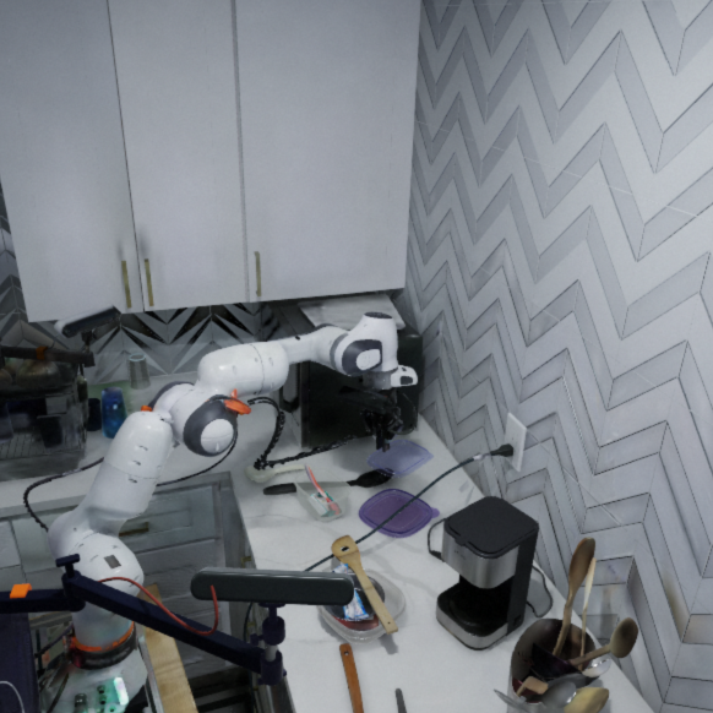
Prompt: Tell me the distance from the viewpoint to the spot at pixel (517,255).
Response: 156 cm

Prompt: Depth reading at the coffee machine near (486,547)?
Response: 131 cm

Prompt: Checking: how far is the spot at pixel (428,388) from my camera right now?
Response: 216 cm

